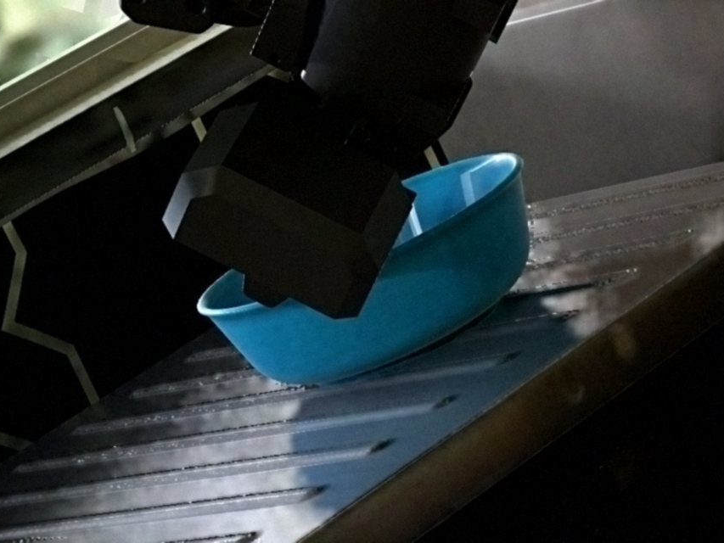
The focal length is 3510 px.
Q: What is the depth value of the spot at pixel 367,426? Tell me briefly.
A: The spot at pixel 367,426 sits about 107.1 cm away.
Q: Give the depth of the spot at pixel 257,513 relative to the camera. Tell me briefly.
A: Its depth is about 102.9 cm.
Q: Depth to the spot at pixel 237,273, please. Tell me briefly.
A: Around 118.5 cm.
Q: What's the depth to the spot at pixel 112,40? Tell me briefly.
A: 162.9 cm.
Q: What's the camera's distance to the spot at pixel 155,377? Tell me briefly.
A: That's 128.9 cm.
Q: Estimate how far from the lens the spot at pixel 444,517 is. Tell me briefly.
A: 100.8 cm.
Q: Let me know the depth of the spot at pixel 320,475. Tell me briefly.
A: It's about 103.9 cm away.
